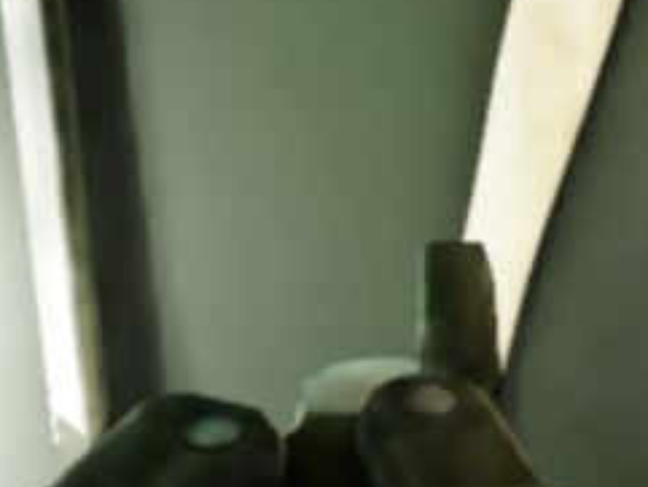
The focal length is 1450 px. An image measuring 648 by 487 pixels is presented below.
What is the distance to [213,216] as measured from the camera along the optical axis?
0.28m

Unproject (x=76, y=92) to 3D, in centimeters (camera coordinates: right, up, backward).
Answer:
(-4.6, 2.8, -27.1)

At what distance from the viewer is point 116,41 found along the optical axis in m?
0.27

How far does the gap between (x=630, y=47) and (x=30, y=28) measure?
0.11 metres

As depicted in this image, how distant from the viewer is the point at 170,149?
0.27 metres

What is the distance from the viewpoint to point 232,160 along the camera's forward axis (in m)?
0.28

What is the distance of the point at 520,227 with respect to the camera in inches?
10.54

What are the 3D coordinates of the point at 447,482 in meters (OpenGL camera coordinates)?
(0.010, -0.019, -0.113)

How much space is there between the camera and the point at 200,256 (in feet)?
0.93

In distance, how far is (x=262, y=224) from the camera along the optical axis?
11.01 inches

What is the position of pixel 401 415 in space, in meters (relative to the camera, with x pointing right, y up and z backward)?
(0.007, -0.015, -0.123)

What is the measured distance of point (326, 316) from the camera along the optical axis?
0.941ft

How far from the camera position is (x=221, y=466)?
116 mm
